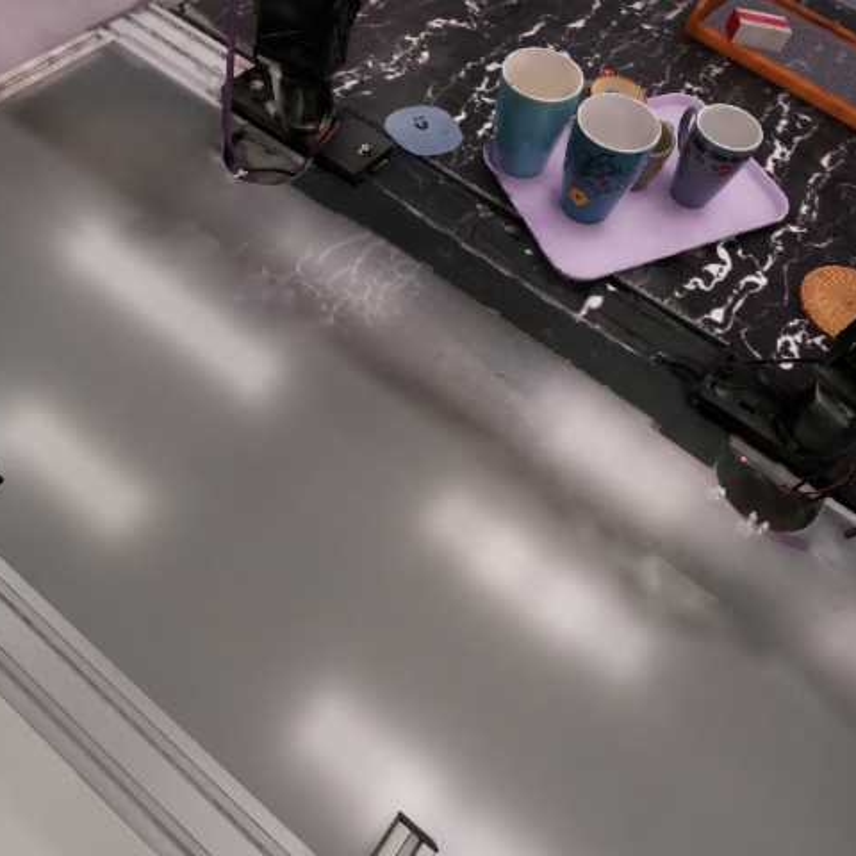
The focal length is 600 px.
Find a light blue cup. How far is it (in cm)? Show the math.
Pixel: (553, 86)
Opposite edges: (495, 107), (570, 120)
Apparent size = √((570 - 495)² + (120 - 107)²) = 76 px
True size ≈ 7.7 cm
Depth = focal length · true size / apparent size = 600 · 7.7 / 76 = 60.8 cm
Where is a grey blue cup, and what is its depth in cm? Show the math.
Pixel: (728, 129)
Opposite edges: (677, 152), (747, 162)
Apparent size = √((747 - 677)² + (162 - 152)²) = 71 px
True size ≈ 6.9 cm
Depth = focal length · true size / apparent size = 600 · 6.9 / 71 = 58.3 cm
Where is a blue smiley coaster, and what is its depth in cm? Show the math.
Pixel: (444, 138)
Opposite edges: (385, 131), (460, 131)
Apparent size = 460 - 385 = 75 px
True size ≈ 8.7 cm
Depth = focal length · true size / apparent size = 600 · 8.7 / 75 = 69.6 cm
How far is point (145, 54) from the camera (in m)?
0.711
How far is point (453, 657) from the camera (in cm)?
45.0
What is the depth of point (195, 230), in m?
0.603
